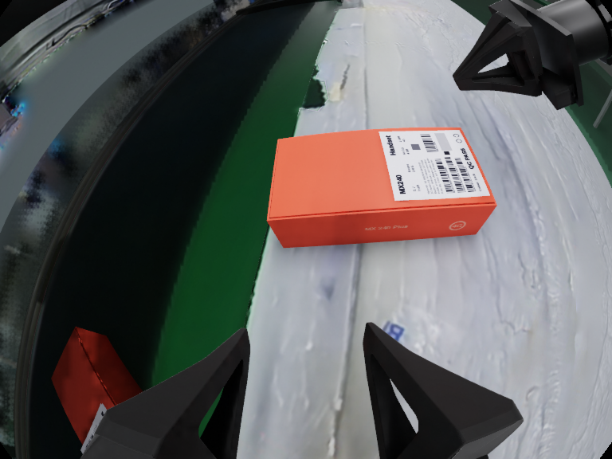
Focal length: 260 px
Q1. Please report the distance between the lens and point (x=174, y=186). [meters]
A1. Point (x=174, y=186) sits about 0.320 meters away.

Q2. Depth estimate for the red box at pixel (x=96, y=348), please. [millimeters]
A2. 188 millimeters or so.

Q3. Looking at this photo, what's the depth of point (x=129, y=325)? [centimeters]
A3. Approximately 23.0 centimeters.

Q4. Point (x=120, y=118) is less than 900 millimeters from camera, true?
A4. Yes

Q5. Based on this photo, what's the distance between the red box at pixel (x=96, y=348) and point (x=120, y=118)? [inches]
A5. It's about 22.9 inches.

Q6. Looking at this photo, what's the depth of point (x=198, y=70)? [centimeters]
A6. It's 54.3 centimeters away.

